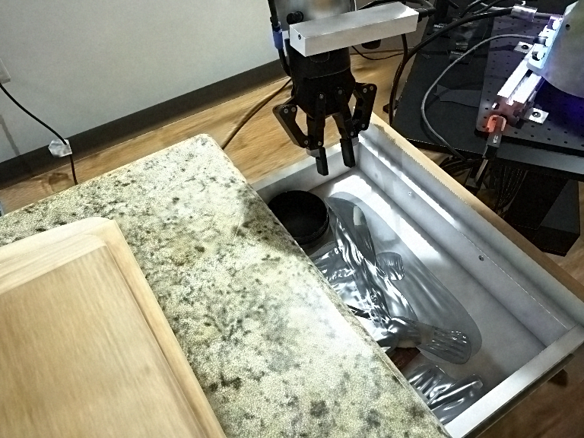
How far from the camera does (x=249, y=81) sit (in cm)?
208.1

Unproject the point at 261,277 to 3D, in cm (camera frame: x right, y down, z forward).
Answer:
(-3.2, 6.1, 48.5)

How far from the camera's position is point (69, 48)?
5.186 ft

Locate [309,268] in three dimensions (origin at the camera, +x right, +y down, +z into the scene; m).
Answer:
(0.019, 0.052, 0.491)

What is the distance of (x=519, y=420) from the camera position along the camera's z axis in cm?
119.1

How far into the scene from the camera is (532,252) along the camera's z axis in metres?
0.54

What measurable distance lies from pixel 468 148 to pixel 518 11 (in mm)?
318

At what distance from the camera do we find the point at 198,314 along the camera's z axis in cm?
46.1

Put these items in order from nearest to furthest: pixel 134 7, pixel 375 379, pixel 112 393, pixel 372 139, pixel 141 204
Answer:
1. pixel 112 393
2. pixel 375 379
3. pixel 141 204
4. pixel 372 139
5. pixel 134 7

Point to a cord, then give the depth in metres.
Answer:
(423, 115), 0.792 metres

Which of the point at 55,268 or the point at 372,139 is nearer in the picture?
the point at 55,268

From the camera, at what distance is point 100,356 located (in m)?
0.40

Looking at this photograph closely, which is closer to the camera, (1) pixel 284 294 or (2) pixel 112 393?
(2) pixel 112 393

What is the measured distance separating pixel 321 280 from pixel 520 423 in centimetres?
100.3

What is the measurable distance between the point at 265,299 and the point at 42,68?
1.50 meters

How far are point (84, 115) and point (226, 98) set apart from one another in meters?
0.60

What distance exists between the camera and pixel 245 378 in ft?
1.37

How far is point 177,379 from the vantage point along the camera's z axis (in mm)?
404
